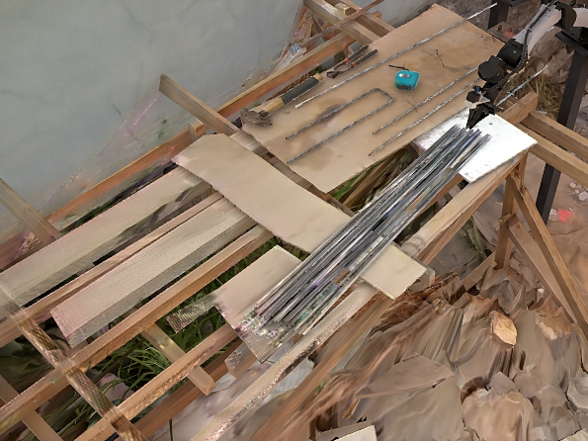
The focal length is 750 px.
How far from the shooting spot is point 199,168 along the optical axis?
2469 mm

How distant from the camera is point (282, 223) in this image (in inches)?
89.66

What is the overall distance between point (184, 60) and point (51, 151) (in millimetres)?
642

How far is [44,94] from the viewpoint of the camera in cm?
266.1

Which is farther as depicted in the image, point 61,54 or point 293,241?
point 61,54

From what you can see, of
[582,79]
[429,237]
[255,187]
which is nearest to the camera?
[429,237]

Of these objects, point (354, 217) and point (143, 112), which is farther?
point (143, 112)

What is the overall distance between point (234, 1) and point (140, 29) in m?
0.444

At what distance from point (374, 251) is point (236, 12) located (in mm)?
1381

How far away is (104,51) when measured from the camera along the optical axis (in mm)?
2735

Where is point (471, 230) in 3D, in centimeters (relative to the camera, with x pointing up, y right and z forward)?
(-4.6, 79.3, 333.8)

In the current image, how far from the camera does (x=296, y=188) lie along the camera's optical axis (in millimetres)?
2371

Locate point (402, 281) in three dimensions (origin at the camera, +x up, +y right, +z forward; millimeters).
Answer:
(-171, 305, 2098)

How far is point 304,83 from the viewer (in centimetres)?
265.9

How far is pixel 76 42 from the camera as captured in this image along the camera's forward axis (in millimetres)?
2634

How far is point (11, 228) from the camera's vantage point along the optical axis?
2.882 meters

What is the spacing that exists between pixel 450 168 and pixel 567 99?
82.8 cm

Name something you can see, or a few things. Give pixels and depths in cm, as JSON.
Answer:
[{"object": "white board", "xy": [508, 145], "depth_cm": 241.7}, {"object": "pale plywood plank", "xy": [253, 188], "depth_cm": 238.8}, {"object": "long wooden beam", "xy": [329, 328], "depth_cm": 203.8}]
